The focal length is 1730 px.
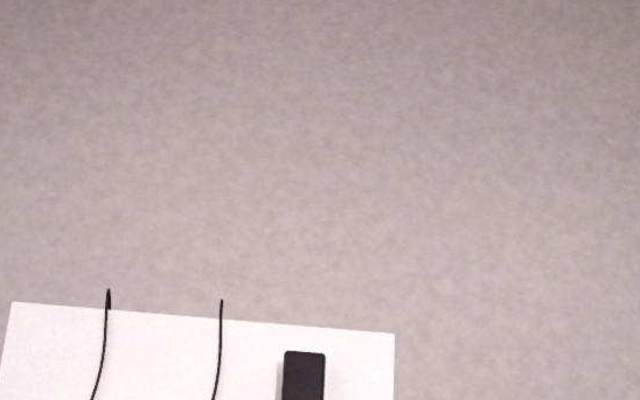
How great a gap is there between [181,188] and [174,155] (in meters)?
0.083

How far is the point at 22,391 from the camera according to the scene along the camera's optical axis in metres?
2.342

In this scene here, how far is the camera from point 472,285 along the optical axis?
10.883ft

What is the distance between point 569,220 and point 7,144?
3.680 feet

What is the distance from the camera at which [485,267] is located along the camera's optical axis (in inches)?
131.69

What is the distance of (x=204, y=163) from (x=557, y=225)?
2.326ft

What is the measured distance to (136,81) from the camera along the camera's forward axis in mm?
3556

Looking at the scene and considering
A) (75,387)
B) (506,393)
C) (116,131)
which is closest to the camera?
(75,387)

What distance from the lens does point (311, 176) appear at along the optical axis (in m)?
3.444

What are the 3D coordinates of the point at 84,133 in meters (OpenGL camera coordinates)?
(-0.469, 0.133, -3.461)

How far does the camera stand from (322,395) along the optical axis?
2340mm

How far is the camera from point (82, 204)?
11.002 ft

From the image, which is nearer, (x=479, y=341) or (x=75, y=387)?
(x=75, y=387)

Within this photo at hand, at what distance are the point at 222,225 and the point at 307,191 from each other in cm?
19.0

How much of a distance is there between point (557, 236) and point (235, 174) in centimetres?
64.7

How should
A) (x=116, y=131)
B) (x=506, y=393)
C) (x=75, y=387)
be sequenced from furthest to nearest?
(x=116, y=131)
(x=506, y=393)
(x=75, y=387)

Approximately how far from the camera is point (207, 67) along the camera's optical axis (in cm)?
359.6

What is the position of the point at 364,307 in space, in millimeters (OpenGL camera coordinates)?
(85, -202, -3265)

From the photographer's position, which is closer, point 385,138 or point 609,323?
point 609,323

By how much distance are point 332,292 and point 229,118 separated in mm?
464

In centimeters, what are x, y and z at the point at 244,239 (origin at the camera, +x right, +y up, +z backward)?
(-14.5, -7.6, -333.6)

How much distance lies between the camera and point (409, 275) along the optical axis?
3318 millimetres

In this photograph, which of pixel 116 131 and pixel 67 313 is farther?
pixel 116 131
